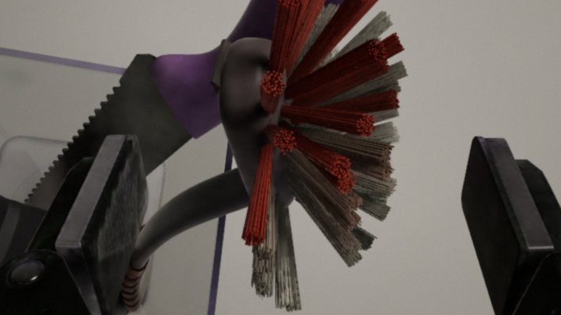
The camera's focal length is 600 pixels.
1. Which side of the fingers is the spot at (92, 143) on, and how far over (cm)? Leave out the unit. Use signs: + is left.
+8
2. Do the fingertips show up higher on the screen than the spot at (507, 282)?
yes
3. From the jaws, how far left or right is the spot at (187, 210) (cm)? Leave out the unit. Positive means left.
+4
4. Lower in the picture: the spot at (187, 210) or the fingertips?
the spot at (187, 210)
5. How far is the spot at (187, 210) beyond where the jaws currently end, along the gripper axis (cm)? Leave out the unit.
3
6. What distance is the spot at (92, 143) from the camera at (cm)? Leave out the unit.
23
